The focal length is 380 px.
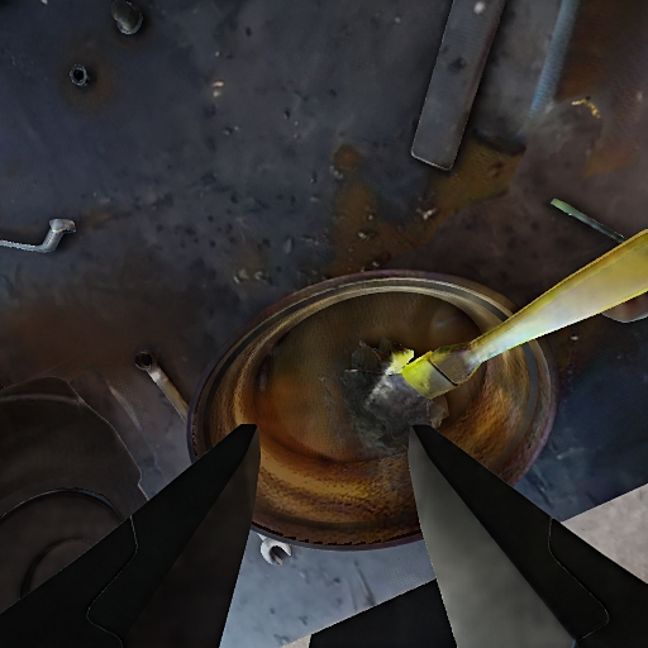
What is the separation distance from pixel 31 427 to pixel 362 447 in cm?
17.0

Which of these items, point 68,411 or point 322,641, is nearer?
point 68,411

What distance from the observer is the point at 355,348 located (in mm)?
221

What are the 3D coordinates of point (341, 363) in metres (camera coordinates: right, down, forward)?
(0.010, 0.024, 0.223)

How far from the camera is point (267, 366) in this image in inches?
9.11

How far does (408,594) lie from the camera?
12.28 inches

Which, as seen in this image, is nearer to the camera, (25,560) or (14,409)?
(25,560)

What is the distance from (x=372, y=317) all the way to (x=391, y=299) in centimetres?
1.5

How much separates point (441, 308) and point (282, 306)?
3.75 inches

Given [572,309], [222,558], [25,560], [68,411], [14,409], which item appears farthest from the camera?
[68,411]

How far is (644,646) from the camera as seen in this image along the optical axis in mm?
36

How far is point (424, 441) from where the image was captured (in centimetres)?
7.8

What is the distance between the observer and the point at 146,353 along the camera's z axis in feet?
0.798

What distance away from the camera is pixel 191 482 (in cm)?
6.3

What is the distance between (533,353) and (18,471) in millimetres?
225

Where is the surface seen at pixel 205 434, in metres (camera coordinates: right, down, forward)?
(-0.059, 0.055, 0.188)

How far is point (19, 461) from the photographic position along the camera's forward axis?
16.7 cm
